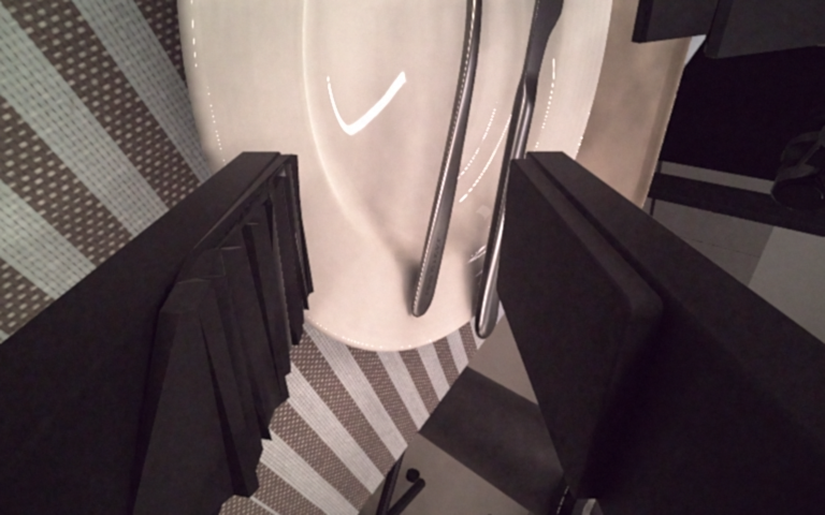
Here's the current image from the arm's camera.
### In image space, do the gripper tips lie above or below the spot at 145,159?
below

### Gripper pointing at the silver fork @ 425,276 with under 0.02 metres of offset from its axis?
no

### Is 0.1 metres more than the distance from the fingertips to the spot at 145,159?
yes

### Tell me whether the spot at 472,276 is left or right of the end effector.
right

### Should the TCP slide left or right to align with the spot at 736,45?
right

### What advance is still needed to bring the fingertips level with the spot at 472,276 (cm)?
around 9.4 centimetres

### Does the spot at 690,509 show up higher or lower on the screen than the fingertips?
lower

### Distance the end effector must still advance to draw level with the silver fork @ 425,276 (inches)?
around 2.4 inches

